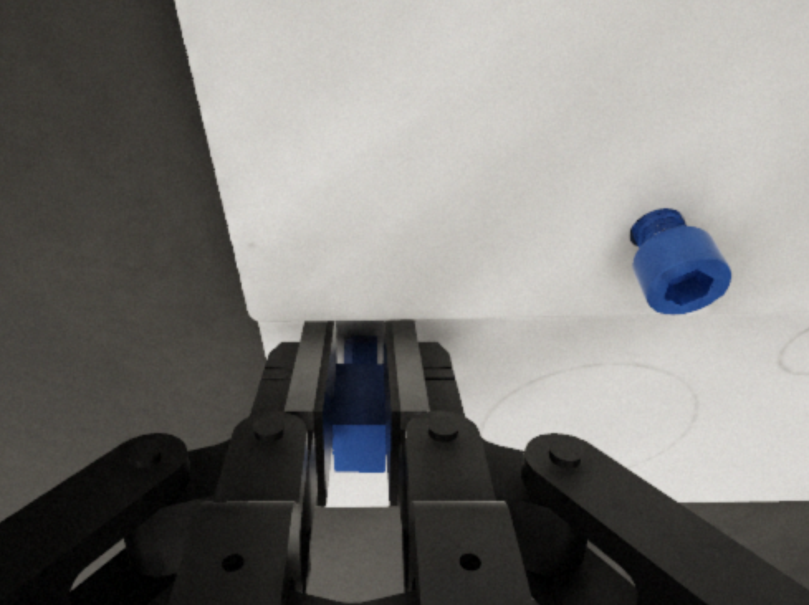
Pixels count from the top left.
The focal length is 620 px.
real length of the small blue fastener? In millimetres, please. 18 mm
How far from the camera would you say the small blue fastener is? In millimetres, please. 103 mm
